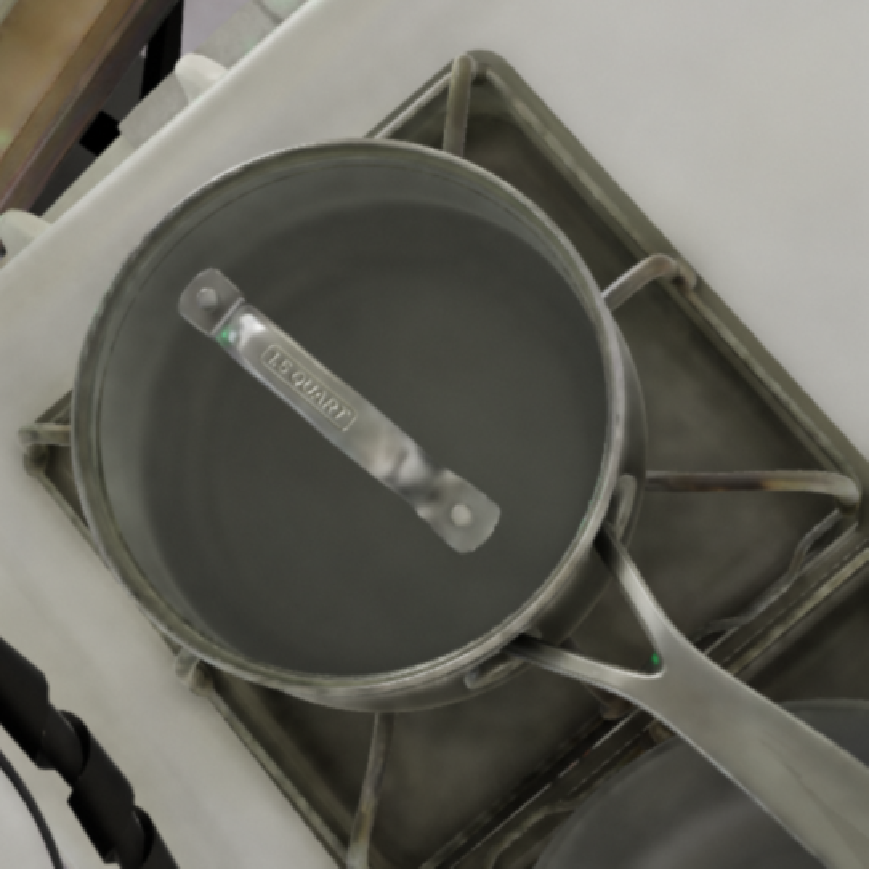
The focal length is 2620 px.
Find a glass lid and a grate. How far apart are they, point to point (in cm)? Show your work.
Glass lid: pixel (318, 427), depth: about 74.1 cm
Grate: pixel (696, 483), depth: about 84.4 cm
Difference in the image plane: about 12.2 cm
Depth difference = 84.4 - 74.1 = 10.3 cm
Distance = sqrt(difference in the image plane^2 + depth difference^2) = sqrt(12.2^2 + 10.3^2) = 16.0 cm
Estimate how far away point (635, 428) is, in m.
0.809
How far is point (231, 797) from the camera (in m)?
0.896
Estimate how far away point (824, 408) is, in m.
0.876
